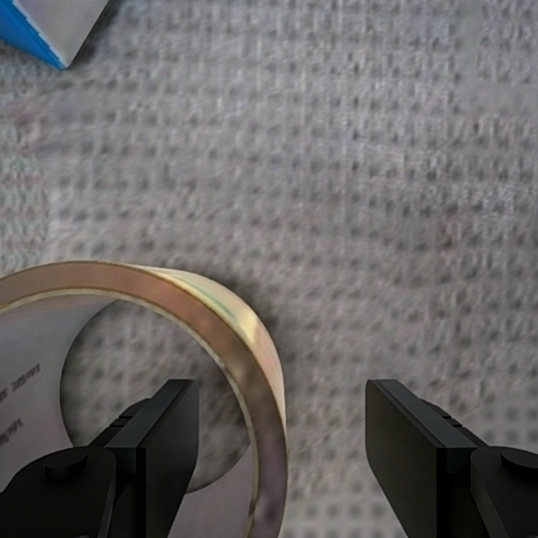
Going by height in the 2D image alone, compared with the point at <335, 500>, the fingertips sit higher.
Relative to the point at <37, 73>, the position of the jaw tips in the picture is lower.
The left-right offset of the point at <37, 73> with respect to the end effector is 86 mm left.
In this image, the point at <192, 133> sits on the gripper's left.
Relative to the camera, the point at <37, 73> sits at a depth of 124 mm.
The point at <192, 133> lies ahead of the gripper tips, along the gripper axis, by 38 mm.
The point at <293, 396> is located 39 mm from the end effector's fingertips.
